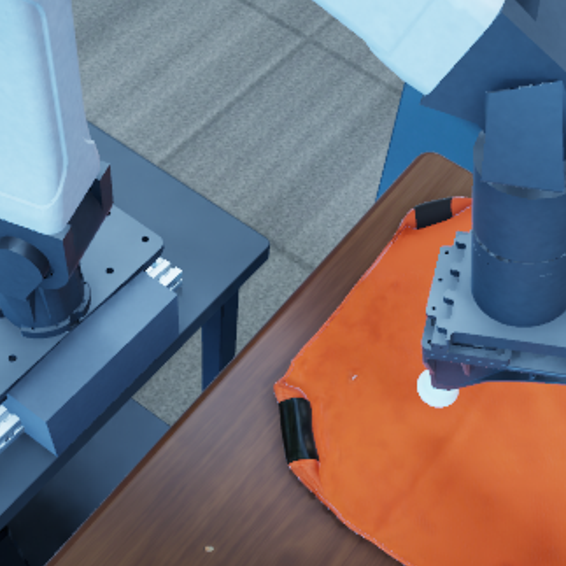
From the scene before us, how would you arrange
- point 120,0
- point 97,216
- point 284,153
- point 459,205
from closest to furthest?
point 97,216 → point 459,205 → point 284,153 → point 120,0

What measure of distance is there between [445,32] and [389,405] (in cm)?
36.4

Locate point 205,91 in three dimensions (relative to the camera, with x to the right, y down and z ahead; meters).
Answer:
(-0.158, -0.393, 1.896)

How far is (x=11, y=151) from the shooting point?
0.509 m

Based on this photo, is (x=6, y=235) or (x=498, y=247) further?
(x=6, y=235)

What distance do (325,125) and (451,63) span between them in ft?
5.055

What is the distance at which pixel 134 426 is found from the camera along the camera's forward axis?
4.250 ft

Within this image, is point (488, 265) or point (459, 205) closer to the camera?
point (488, 265)

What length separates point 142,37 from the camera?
1.972m

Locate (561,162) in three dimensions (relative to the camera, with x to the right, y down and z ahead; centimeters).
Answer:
(11.3, -4.9, 36.1)

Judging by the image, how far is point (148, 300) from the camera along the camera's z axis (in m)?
0.700

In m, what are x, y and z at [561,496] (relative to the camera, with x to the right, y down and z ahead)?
(0.198, 0.152, 0.620)

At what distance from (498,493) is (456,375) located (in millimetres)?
122

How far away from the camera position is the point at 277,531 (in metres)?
0.596

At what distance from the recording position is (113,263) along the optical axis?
0.708 m

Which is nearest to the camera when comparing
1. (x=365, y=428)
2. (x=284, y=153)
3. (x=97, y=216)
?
(x=97, y=216)

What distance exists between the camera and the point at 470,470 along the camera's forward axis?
24.68 inches

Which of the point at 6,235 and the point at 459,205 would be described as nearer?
the point at 6,235

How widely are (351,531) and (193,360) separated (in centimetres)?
95.6

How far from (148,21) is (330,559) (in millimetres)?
1631

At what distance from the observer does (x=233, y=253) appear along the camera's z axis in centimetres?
80.9

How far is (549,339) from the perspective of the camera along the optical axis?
46.8cm

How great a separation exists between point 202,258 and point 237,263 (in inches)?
1.23
